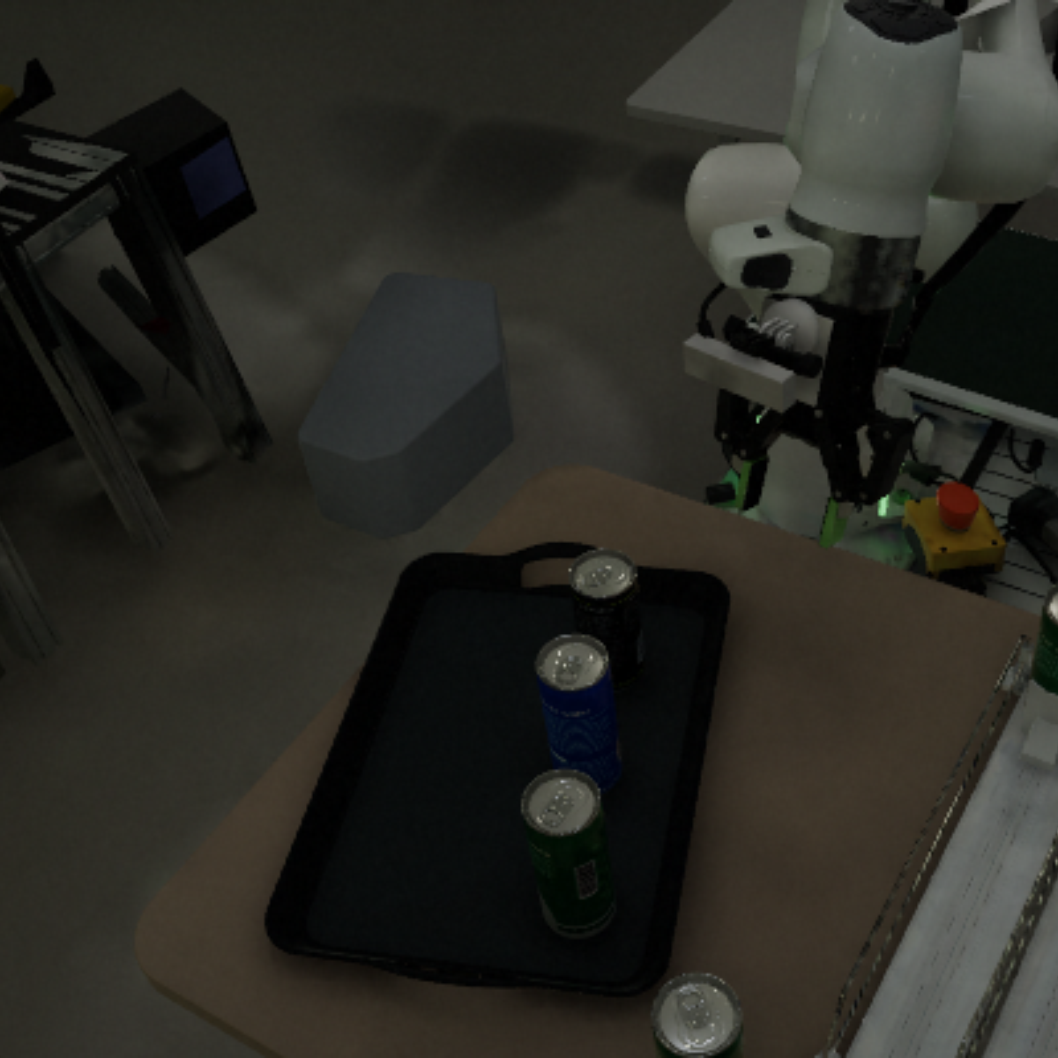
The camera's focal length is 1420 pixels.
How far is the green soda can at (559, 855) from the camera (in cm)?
94.1
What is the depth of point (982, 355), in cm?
156.5
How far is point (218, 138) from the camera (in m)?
2.439
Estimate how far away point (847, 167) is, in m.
0.851
